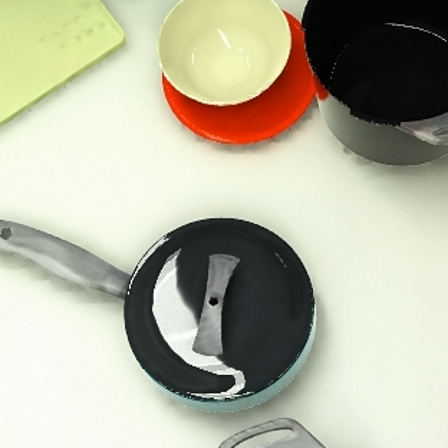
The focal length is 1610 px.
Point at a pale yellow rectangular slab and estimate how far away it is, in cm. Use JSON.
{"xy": [25, 10], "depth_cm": 104.6}
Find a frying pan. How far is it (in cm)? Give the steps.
Pixel: (65, 256)
Opposite edges: (51, 274), (65, 239)
Size in pixels = sqrt((65 - 51)^2 + (274 - 239)^2) = 38 px
True size ≈ 2.3 cm
Depth = focal length * true size / size in pixels = 1610 * 2.3 / 38 = 97.4 cm
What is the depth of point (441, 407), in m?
0.934
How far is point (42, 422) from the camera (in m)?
0.965
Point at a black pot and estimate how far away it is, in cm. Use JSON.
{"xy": [392, 50], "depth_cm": 100.8}
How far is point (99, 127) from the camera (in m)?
1.022
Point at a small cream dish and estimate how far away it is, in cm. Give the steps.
Pixel: (218, 26)
Opposite edges: (180, 0), (267, 87)
Size in pixels = sqrt((267 - 180)^2 + (87 - 0)^2) = 123 px
True size ≈ 7.8 cm
Depth = focal length * true size / size in pixels = 1610 * 7.8 / 123 = 102.1 cm
